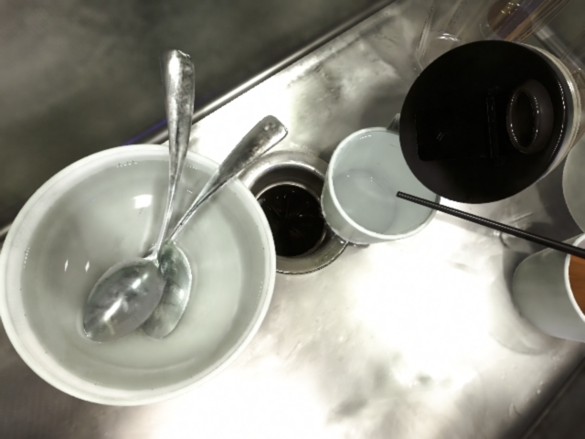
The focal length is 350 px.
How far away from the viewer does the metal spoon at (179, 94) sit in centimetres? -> 23.1
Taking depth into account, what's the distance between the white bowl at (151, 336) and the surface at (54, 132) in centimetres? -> 15.1
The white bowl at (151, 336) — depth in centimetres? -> 22.7
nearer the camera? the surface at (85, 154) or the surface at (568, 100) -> surface at (568, 100)
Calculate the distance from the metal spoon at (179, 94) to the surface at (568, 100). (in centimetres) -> 22.3
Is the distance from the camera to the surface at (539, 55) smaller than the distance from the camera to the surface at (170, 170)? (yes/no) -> yes
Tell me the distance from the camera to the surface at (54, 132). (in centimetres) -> 23.6
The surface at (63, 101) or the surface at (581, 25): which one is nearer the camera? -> surface at (63, 101)
